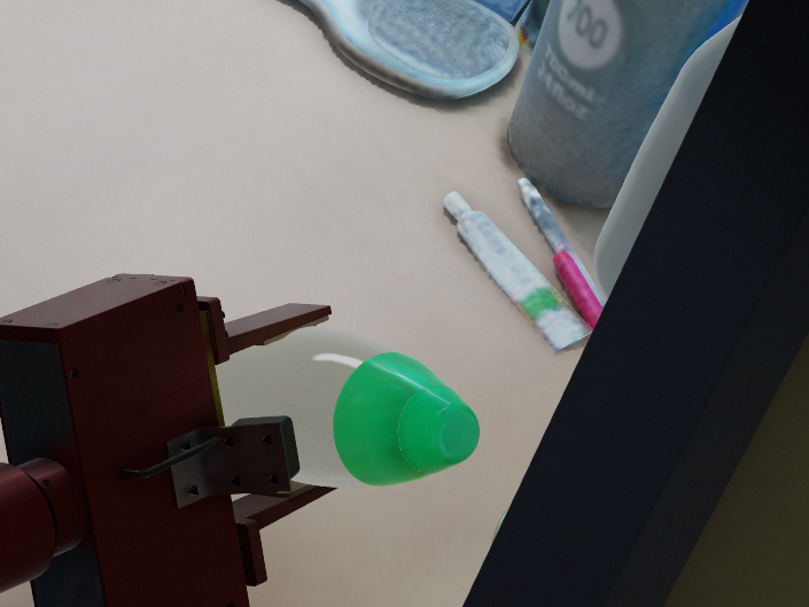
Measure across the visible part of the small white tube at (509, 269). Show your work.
Physical size ~ 9.5 cm
Edges: (446, 196), (574, 343)
Size in pixels = sqrt((574 - 446)**2 + (343 - 196)**2) = 195 px
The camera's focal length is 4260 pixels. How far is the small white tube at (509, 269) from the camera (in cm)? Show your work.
Depth = focal length * physical size / size in pixels = 4260 * 9.5 / 195 = 207.5 cm
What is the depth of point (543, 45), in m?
2.00
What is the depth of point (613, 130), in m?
1.99
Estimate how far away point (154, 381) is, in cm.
163.6
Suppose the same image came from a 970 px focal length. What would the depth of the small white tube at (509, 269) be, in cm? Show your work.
Depth = focal length * physical size / size in pixels = 970 * 9.5 / 195 = 47.3 cm
